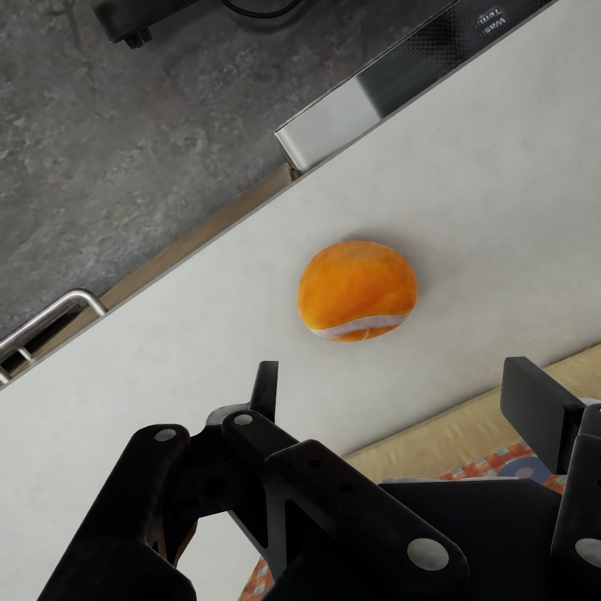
Q1. What's the distance from my viewpoint to the orange ball seen at (352,276)? Use a full sentence.
A1. The camera is separated from the orange ball seen at (352,276) by 18 centimetres.

Q2. Need to know if point (261,519) is further from the camera than point (242,128).
A2. nope

Q3. depth from camera for point (237,537)
Use a full sentence.
A3. The estimated depth of point (237,537) from the camera is 29 centimetres.

Q4. Tell me whether point (144,1) is closer to the camera than point (530,517).
A4. nope

